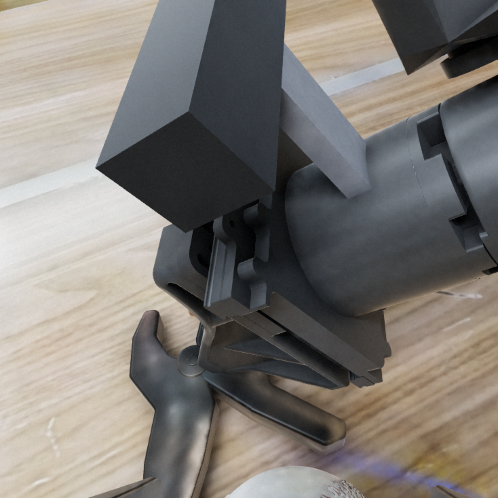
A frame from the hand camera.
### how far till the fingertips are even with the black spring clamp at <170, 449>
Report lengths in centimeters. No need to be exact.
7 centimeters in the pointing direction.

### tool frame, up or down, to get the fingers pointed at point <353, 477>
You'd move down.

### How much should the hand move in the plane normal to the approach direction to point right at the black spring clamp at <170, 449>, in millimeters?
Move 58 millimeters left and 65 millimeters down.

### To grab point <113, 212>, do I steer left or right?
Left!

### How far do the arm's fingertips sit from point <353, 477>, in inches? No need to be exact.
I estimate 5 inches.

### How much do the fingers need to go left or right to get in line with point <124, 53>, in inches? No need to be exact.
Best guess: 6 inches left.

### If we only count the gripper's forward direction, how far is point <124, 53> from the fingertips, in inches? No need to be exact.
15 inches or so.

